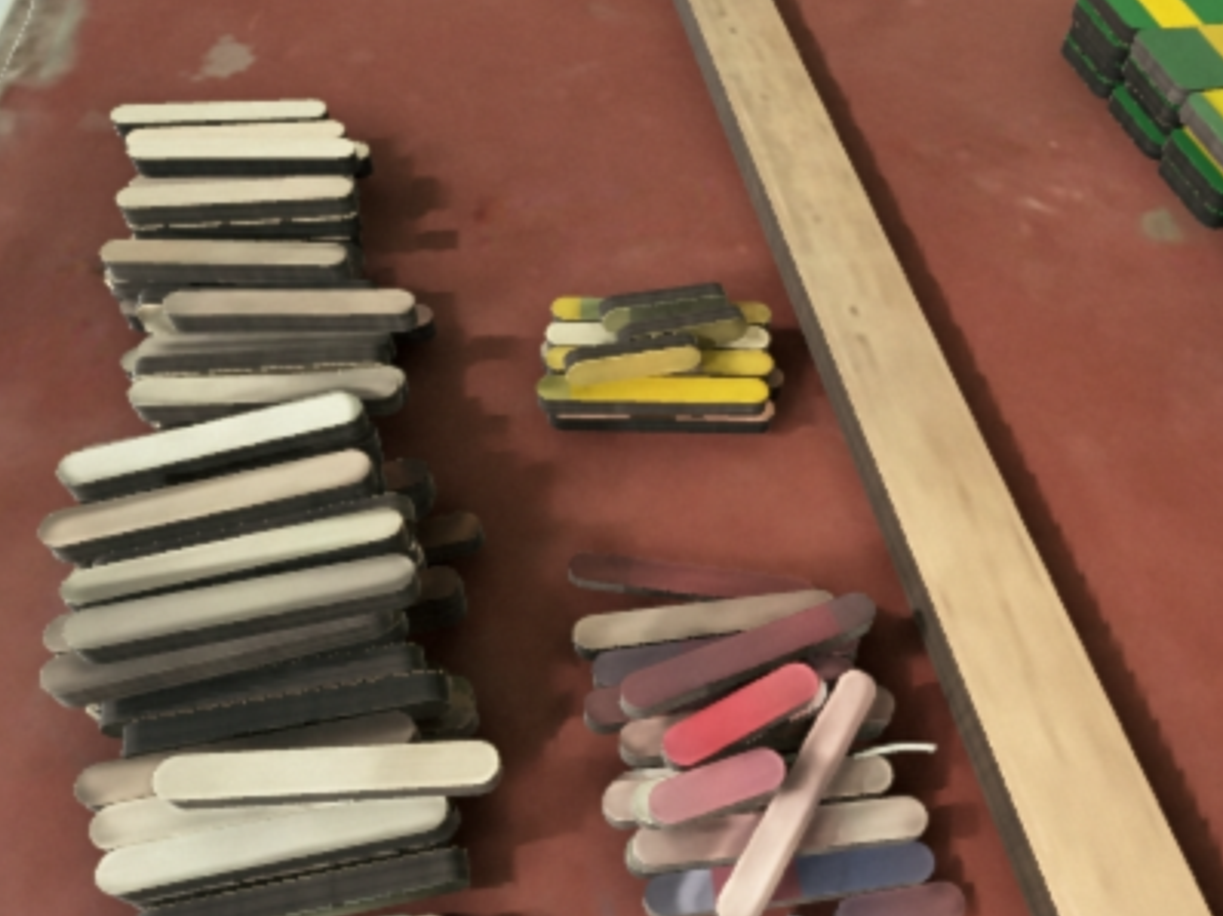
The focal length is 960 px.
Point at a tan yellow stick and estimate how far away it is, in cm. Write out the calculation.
Location: (597, 370)
Opposite edges: (566, 369), (699, 348)
Span in pixels = sqrt((699 - 566)^2 + (369 - 348)^2) = 135 px
Actual span: about 2.8 cm
Distance from the camera = focal length * actual span / span in pixels = 960 * 2.8 / 135 = 19.9 cm
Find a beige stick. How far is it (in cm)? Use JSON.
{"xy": [880, 816], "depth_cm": 15.6}
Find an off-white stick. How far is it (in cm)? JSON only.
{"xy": [204, 862], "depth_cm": 13.7}
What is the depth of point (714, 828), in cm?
15.3
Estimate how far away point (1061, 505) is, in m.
0.207
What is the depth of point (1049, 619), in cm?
17.9
